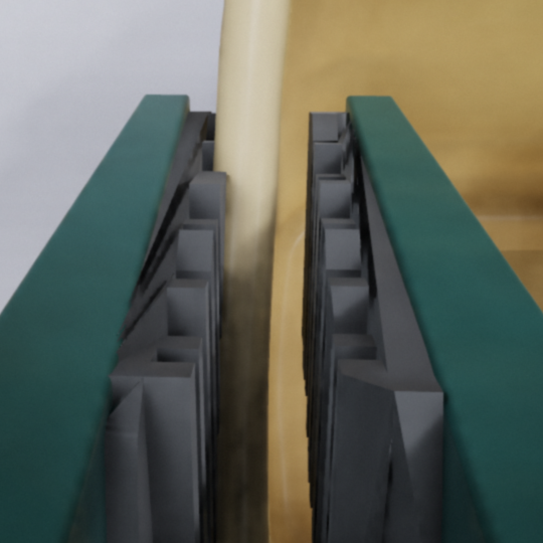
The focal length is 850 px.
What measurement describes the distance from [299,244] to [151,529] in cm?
12.9

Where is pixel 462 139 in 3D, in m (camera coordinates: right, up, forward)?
(0.029, 0.020, 0.131)

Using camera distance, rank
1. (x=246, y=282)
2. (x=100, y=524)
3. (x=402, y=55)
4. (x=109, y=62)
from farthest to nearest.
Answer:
1. (x=109, y=62)
2. (x=402, y=55)
3. (x=246, y=282)
4. (x=100, y=524)

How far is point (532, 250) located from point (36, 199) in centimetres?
10.7

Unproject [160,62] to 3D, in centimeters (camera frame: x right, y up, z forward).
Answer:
(-2.6, 4.9, 19.7)

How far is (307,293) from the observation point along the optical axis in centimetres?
7.3

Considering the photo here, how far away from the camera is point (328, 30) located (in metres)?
0.095

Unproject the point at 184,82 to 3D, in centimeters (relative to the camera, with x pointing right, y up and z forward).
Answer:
(-2.0, 4.4, 19.6)

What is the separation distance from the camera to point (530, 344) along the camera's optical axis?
0.039 metres

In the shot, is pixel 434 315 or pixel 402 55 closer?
pixel 434 315

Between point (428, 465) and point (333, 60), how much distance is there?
0.075 meters

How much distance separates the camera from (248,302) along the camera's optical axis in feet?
0.197

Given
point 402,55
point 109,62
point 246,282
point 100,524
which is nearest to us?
point 100,524

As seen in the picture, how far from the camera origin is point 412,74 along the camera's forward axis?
0.109 m

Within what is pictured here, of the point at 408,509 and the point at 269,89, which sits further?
the point at 269,89

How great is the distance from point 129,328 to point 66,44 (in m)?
0.172

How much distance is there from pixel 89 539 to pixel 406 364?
0.61 inches

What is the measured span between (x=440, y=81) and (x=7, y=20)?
4.99 inches

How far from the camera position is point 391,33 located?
0.319ft

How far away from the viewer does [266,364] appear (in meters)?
0.061

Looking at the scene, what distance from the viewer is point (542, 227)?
0.168 meters

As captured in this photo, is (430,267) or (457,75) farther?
(457,75)

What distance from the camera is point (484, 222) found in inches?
6.61
